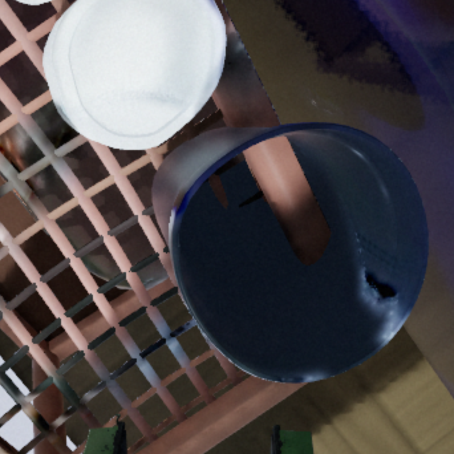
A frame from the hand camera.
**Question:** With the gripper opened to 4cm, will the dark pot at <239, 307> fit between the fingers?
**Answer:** No.

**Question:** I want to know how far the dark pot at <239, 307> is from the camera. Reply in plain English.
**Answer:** It's 28cm away.

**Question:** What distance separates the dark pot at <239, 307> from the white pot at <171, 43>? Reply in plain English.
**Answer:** They're about 11cm apart.

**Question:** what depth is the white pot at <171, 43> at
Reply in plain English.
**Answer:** Close to 23cm.

